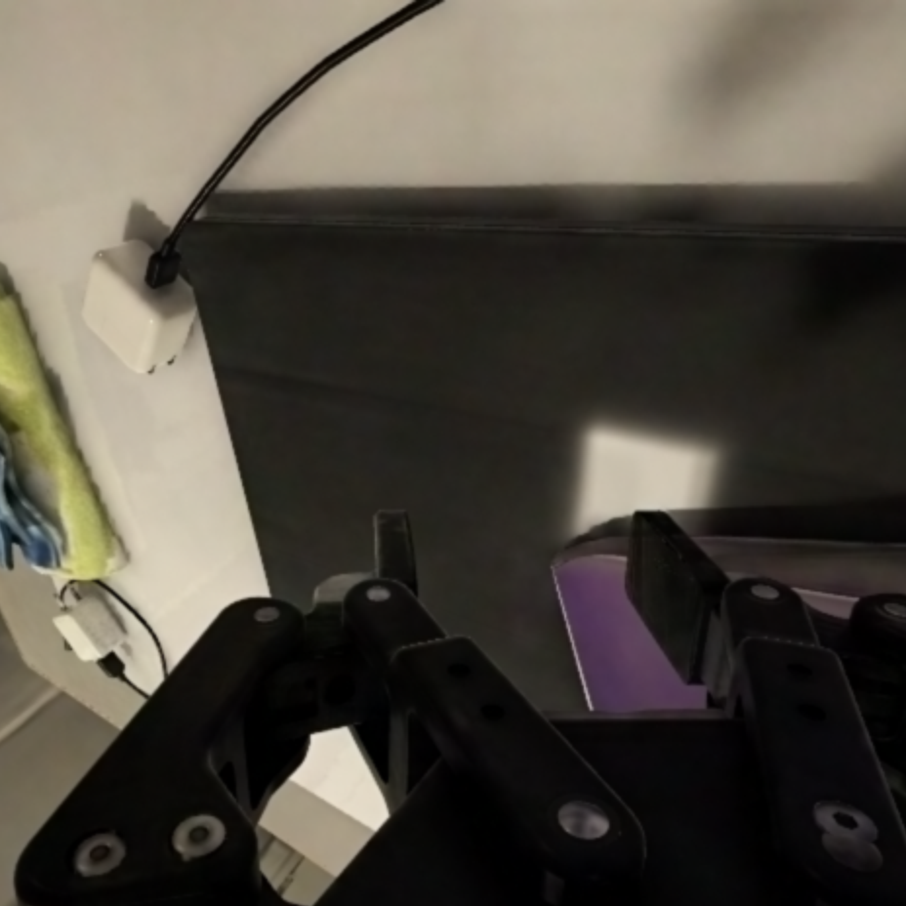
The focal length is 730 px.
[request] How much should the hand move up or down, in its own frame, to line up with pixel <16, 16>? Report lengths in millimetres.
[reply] For the arm to point straight at pixel <16, 16>, its up/down shift in the gripper's frame is 151 mm up.
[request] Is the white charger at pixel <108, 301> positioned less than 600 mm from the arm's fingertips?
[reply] yes
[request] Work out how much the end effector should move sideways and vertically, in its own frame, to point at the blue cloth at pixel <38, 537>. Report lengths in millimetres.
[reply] Go 260 mm to the left and 138 mm down.
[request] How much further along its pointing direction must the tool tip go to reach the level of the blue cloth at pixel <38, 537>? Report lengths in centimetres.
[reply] Around 30 cm forward.
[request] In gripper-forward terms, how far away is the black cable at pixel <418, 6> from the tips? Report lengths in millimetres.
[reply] The black cable at pixel <418, 6>: 87 mm.
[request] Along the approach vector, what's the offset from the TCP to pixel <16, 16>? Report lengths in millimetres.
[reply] Roughly 202 mm ahead of the tips.
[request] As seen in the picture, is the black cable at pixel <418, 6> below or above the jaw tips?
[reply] The black cable at pixel <418, 6> appears above the jaw tips in the picture.
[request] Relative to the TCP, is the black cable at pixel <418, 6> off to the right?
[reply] no
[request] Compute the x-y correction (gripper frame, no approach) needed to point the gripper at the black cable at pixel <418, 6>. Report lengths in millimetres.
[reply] The in-plane displacement from the gripper axis to the black cable at pixel <418, 6> amounts to 20 mm to the left and 129 mm up.
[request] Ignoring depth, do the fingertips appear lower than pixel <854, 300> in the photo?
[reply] Yes.
